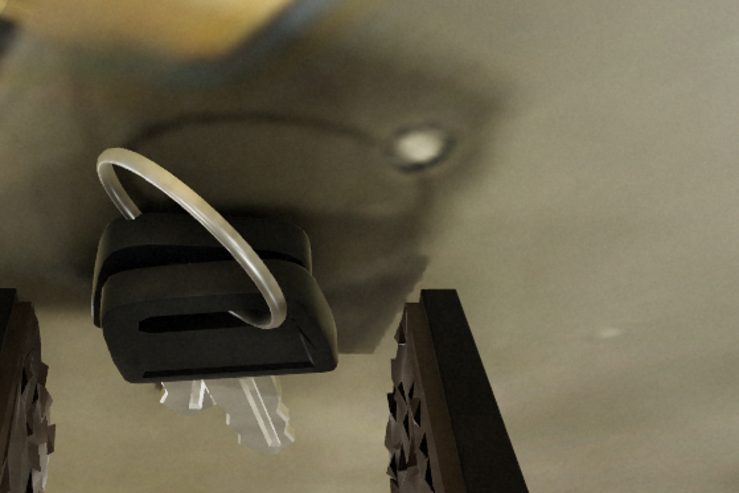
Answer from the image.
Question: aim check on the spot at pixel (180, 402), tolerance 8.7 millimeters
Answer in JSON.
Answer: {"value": false}

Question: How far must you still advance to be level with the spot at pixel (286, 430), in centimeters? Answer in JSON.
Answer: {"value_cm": 0.8}

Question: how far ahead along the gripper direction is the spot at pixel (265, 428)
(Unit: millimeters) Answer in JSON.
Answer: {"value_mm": 8}

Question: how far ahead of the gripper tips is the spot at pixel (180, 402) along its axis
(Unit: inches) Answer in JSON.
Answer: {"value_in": 0.6}

